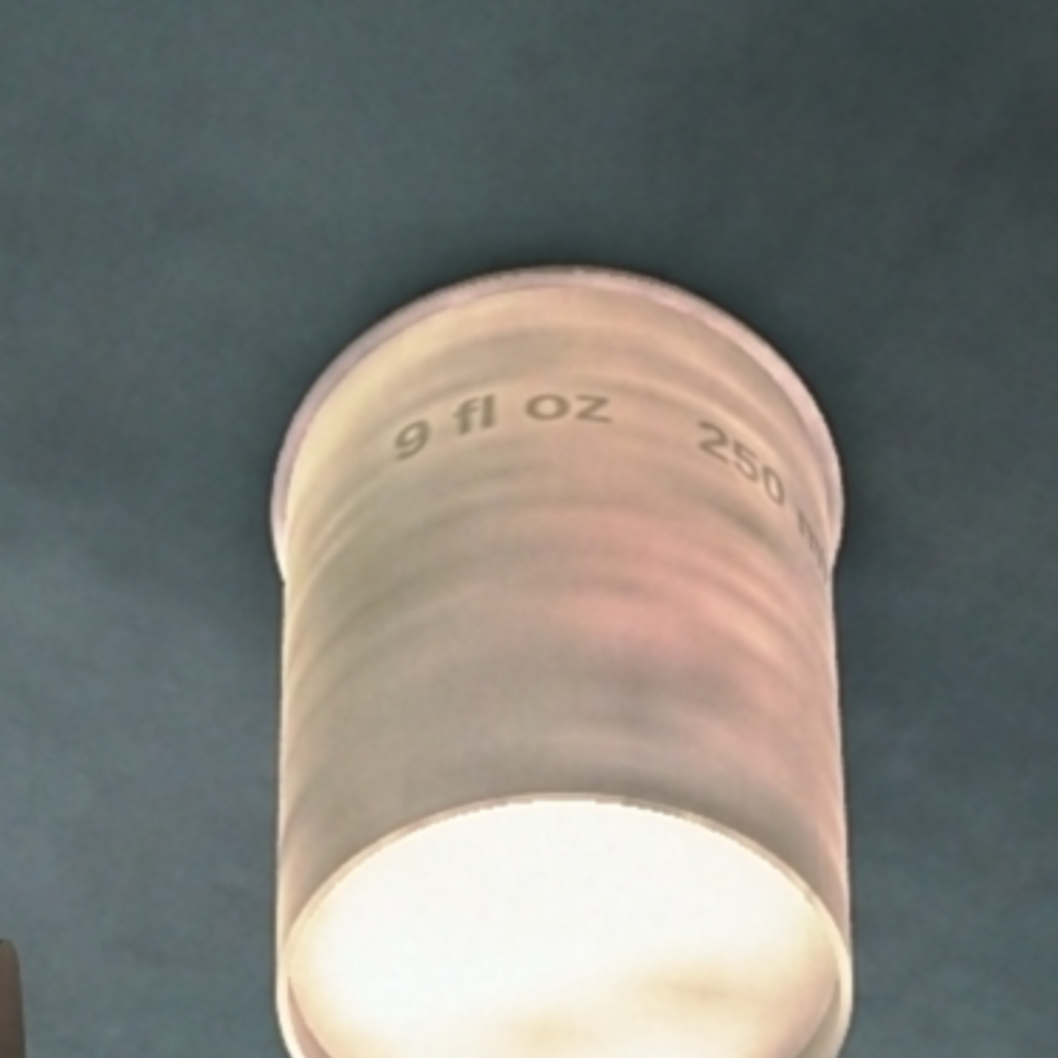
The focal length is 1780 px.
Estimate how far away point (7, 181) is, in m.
0.209
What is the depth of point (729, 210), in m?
0.210
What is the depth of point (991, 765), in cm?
25.5
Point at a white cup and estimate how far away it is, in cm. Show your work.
Position in the image: (565, 591)
Edge pixels: (282, 731), (837, 724)
Size in pixels = √((837 - 282)² + (731 - 724)²) = 555 px
Physical size ≈ 5.6 cm
Distance = focal length × physical size / size in pixels = 1780 × 5.6 / 555 = 18.0 cm
